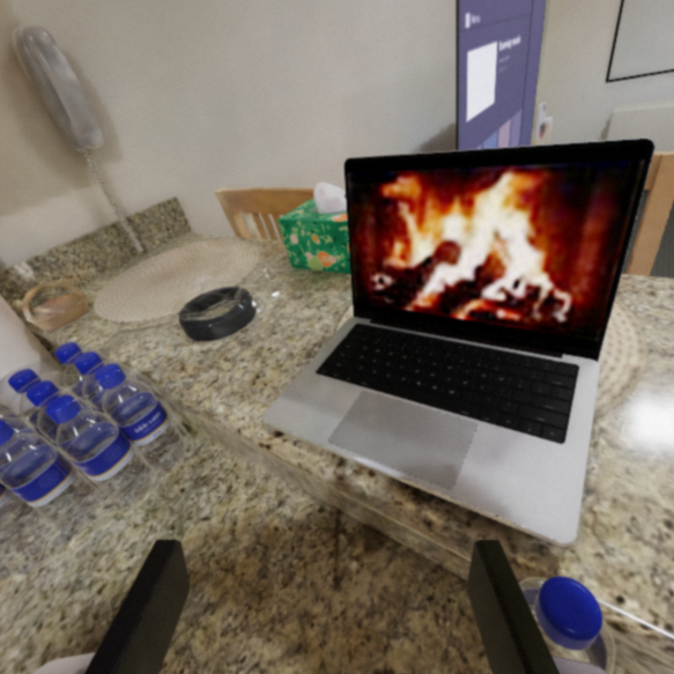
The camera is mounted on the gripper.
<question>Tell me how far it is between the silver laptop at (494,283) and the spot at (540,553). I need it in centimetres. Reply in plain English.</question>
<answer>The silver laptop at (494,283) and the spot at (540,553) sit about 27.3 cm from each other.</answer>
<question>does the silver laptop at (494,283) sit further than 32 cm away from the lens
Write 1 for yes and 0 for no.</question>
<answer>1</answer>
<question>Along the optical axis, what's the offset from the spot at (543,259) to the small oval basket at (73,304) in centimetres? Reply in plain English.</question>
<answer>Compared with the spot at (543,259), the small oval basket at (73,304) is farther from the lens by 43.3 cm.</answer>
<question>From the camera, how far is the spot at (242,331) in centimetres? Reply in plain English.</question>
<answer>The spot at (242,331) lies at roughly 61.9 cm from the camera.</answer>
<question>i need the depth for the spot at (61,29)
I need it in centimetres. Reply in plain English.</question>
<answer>Relative to the camera, the spot at (61,29) sits at a depth of 81.8 cm.</answer>
